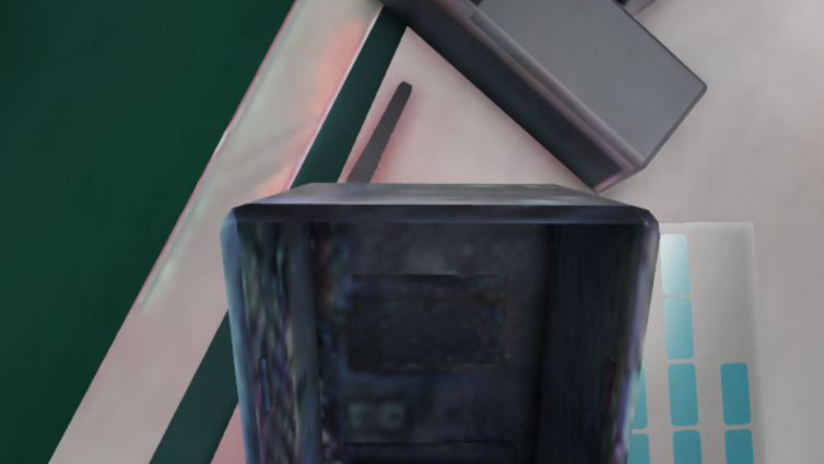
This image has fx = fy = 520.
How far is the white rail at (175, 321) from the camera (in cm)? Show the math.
Actual size ≈ 4.0 cm
Edges: (135, 300), (211, 341)
Apparent size = √((211 - 135)² + (341 - 300)²) = 86 px
Distance from the camera = focal length × actual size / apparent size = 520 × 4.0 / 86 = 24.2 cm
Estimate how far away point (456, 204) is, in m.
0.064
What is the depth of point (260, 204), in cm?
6.4
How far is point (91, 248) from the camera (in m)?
0.255
